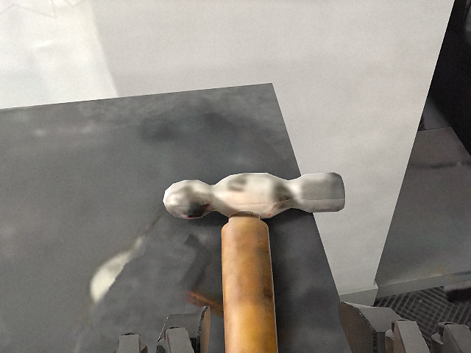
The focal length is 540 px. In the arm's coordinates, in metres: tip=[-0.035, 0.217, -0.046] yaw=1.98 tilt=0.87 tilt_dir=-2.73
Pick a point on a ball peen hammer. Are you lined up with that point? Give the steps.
Ball peen hammer: at (260, 193)
Where the gripper would land if it went straight down: (272, 346)
Error right in the image ≈ 0.000 m
Error up in the image ≈ 0.094 m
Image right, in the arm's axes = (cos(yaw), sin(yaw)) = (cos(1.98), sin(1.98)) = (-0.398, 0.917)
Image up, in the arm's axes = (-sin(yaw), cos(yaw)) = (-0.917, -0.398)
Move = error right * image right + error up * image up = 0.000 * (-0.398, 0.917) + 0.094 * (-0.917, -0.398) = (-0.086, -0.037) m
New position = tip + move = (-0.035, 0.217) + (-0.086, -0.037) = (-0.121, 0.180) m
Distance to move = sqrt((-0.086)^2 + (-0.037)^2) = 0.094 m
Lined up (within 0.02 m)? 0.094 >= 0.02, so no
